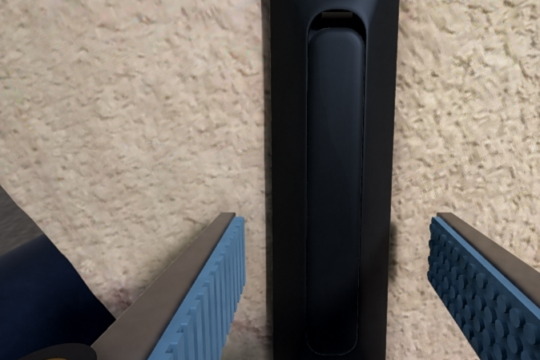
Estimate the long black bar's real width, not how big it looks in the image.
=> 1.8 cm
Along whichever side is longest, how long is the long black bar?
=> 11.6 cm
